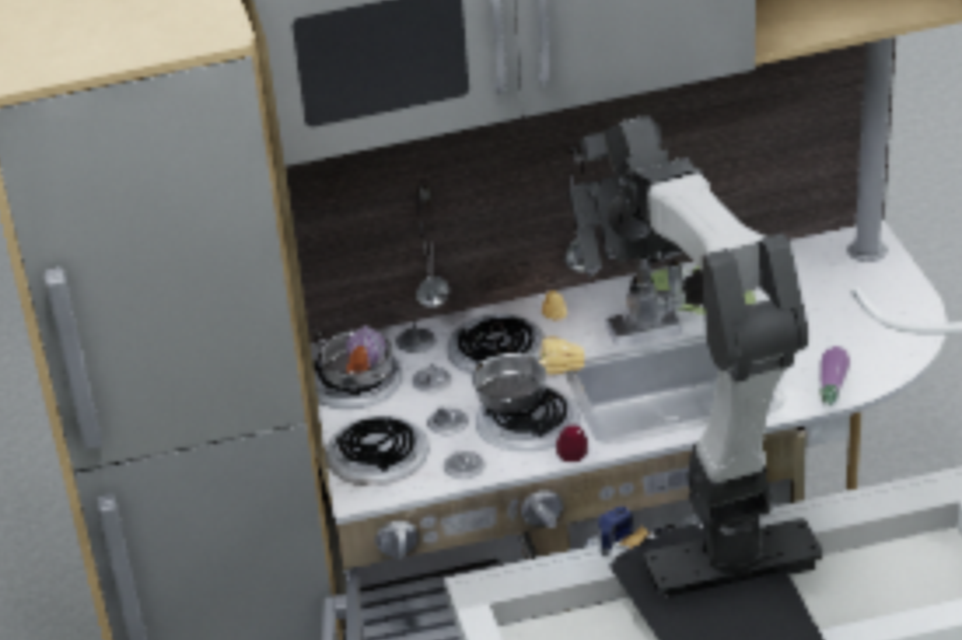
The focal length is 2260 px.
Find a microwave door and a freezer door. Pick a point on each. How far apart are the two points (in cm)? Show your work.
Microwave door: at (323, 36), depth ≈ 254.7 cm
Freezer door: at (141, 257), depth ≈ 254.7 cm
Offset across the image ≈ 32.2 cm
Depth offset = 254.7 - 254.7 = 0.0 cm
Total distance = sqrt(offset across the image^2 + depth offset^2) = sqrt(32.2^2 + 0.0^2) = 32.2 cm
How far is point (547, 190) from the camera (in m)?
3.030
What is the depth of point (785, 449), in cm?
290.6
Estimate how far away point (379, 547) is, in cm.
287.9
